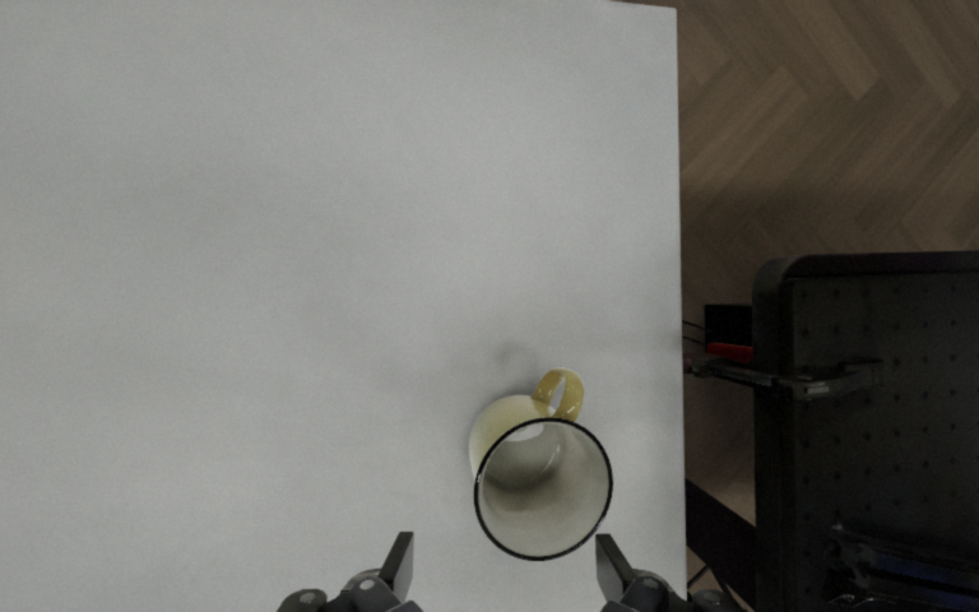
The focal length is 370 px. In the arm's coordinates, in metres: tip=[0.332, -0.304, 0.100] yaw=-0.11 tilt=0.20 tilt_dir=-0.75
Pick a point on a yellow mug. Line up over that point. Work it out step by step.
Yellow mug: at (544, 448)
Spot straight below the gripper: (483, 476)
Gap right in the image ≈ 0.063 m
Gap up in the image ≈ -0.009 m, after correcting for the viewing angle (in raw pixels, the point is above the landing spot)
Image right, in the arm's axes = (cos(yaw), sin(yaw)) = (cos(-0.11), sin(-0.11)) = (0.994, -0.110)
Image up, in the arm's axes = (-sin(yaw), cos(yaw)) = (0.110, 0.994)
Move = gap right · image right + gap up · image up = 0.063 · (0.994, -0.110) + (-0.009) · (0.110, 0.994) = (0.062, -0.016) m
Target = tip + move = (0.332, -0.304) + (0.062, -0.016) = (0.394, -0.320) m
Length of the move = √(0.062² + (-0.016)²) = 0.064 m
Already lined up (within 0.02 m)? 0.064 ≥ 0.02, so no
